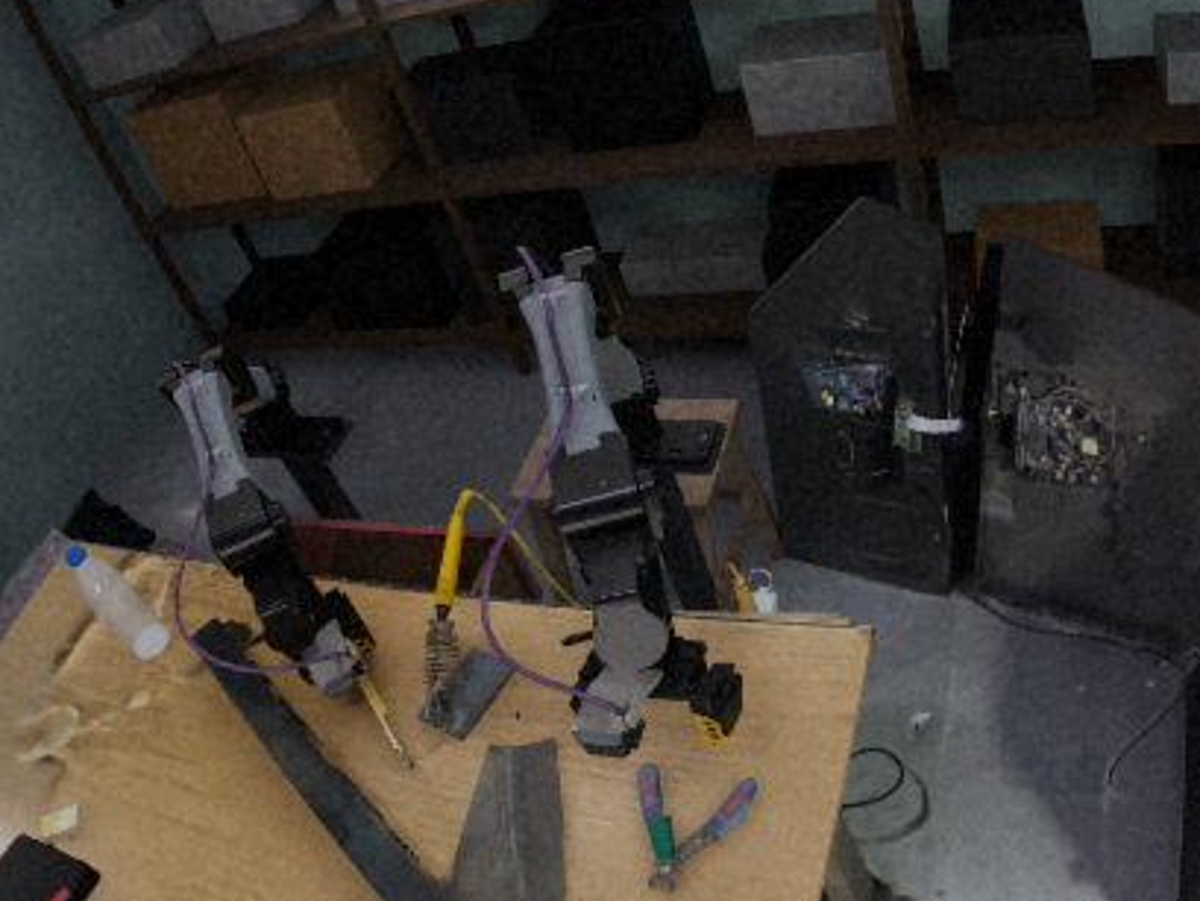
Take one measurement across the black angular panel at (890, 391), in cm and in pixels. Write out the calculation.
True size ≈ 42.0 cm
Opposite edges: (757, 380), (982, 400)
Apparent size = √((982 − 757)² + (400 − 380)²) = 226 px
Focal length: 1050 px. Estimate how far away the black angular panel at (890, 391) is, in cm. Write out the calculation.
Depth = focal length × true size / apparent size = 1050 × 42.0 / 226 = 195.1 cm
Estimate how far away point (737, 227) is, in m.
2.770
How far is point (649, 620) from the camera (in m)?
0.761
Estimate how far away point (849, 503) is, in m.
1.982
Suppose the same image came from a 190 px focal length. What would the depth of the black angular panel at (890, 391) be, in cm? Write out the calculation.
Depth = focal length × true size / apparent size = 190 × 42.0 / 226 = 35.3 cm
